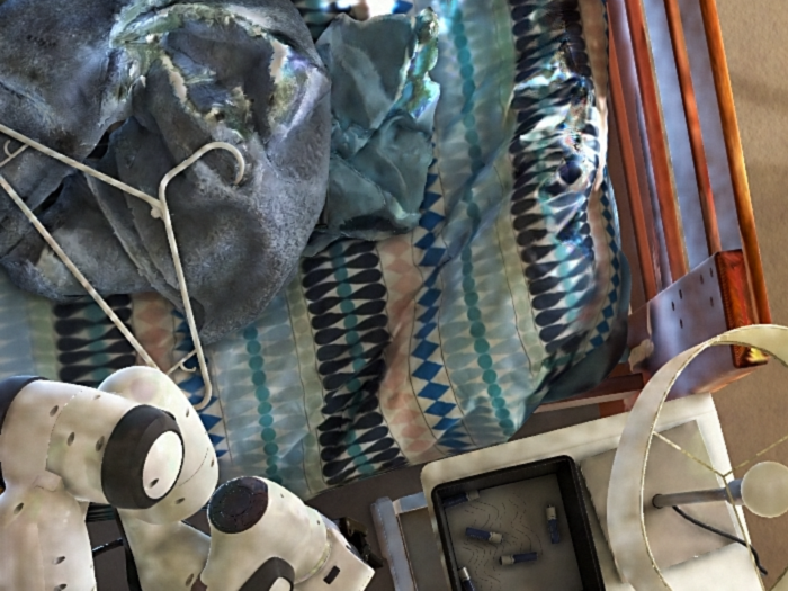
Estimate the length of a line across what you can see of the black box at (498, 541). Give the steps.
Actual size ≈ 17.2 cm
Edges: (443, 554), (589, 521)
Apparent size = √((589 - 443)² + (554 - 521)²) = 150 px
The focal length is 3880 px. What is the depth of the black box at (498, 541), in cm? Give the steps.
Depth = focal length · actual size / apparent size = 3880 · 17.2 / 150 = 444.9 cm
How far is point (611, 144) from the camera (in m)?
4.947
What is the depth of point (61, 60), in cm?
449.0
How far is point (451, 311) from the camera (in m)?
4.500
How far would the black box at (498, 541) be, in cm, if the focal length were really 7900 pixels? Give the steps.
Depth = focal length · actual size / apparent size = 7900 · 17.2 / 150 = 905.9 cm
